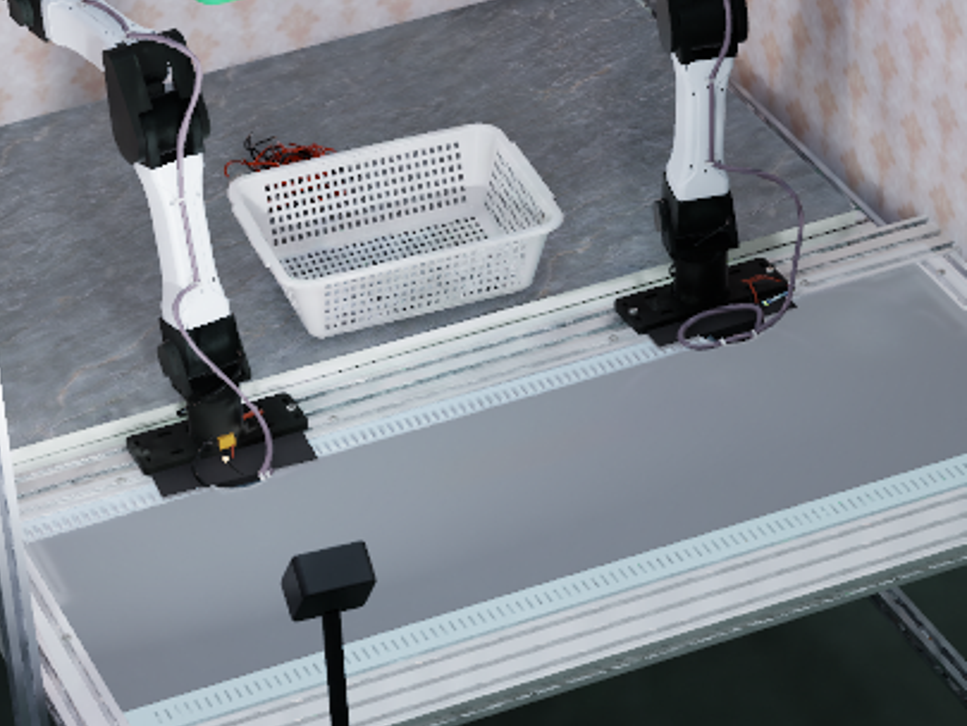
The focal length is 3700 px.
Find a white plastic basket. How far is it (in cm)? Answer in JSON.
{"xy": [490, 139], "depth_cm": 448.2}
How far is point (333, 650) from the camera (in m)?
3.454
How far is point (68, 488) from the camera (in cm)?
412.0
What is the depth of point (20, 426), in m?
4.220
